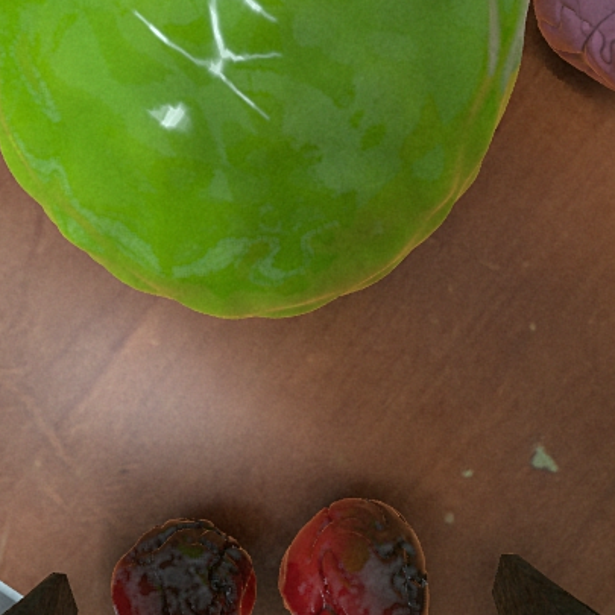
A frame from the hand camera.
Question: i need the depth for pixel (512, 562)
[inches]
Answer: 3.4 inches

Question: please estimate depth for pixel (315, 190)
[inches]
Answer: 1.6 inches

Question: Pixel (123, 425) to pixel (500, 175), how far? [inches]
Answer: 4.3 inches

